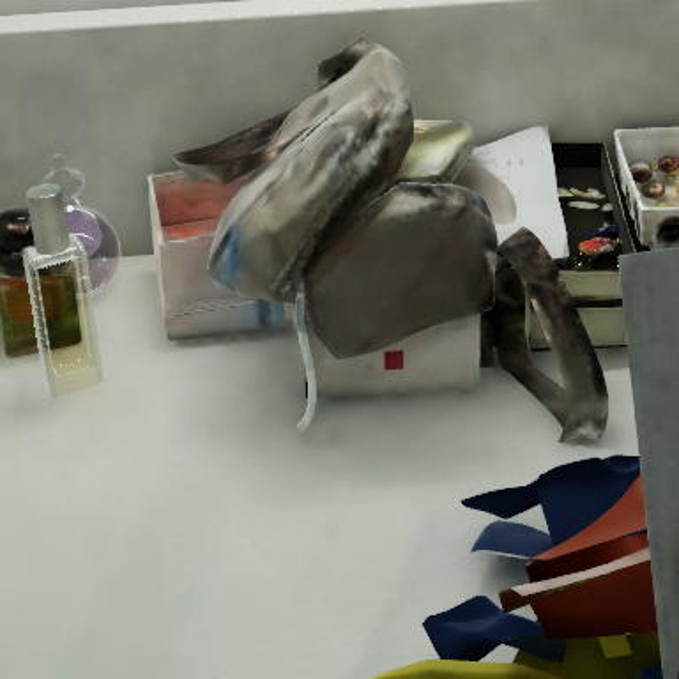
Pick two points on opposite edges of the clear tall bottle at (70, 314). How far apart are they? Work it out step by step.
Physical size ≈ 3.2 cm
Opposite edges: (33, 320), (93, 311)
Size in pixels = √((93 − 33)² + (320 − 311)²) = 61 px
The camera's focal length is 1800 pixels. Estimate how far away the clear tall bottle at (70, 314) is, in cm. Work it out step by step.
Distance from the camera = focal length × physical size ÷ size in pixels = 1800 × 3.2 ÷ 61 = 94.4 cm
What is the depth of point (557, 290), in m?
0.946
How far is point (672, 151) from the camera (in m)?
1.104
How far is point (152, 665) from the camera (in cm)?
80.0
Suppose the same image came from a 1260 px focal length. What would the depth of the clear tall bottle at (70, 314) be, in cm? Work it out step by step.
Distance from the camera = focal length × physical size ÷ size in pixels = 1260 × 3.2 ÷ 61 = 66.1 cm
